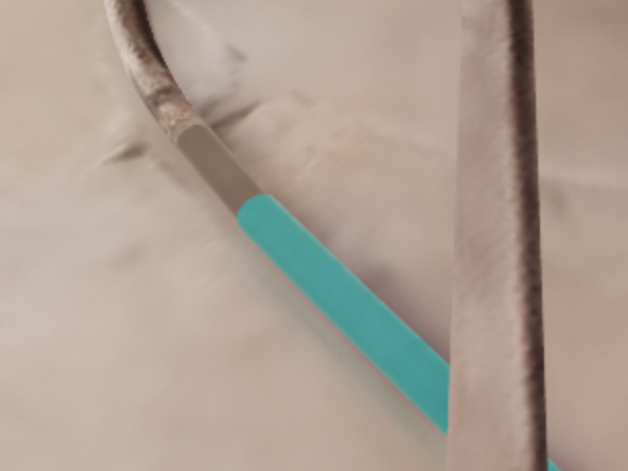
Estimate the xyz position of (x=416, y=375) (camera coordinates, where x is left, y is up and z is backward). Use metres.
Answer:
(-0.031, -0.039, -0.152)

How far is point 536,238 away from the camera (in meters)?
0.10

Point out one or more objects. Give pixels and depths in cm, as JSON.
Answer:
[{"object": "teal hose", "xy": [342, 308], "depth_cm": 17.0}]

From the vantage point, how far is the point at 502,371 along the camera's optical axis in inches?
3.59

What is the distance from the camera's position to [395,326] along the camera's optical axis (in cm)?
16.2

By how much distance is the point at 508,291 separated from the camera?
0.10m

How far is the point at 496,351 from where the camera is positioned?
0.307ft

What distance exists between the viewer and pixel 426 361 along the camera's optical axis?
153 mm

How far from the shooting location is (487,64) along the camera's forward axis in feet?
0.42

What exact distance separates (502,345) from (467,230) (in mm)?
25

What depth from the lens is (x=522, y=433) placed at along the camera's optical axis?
3.33 inches

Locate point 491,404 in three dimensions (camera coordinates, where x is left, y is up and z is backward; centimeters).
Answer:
(-3.2, -2.9, -8.9)
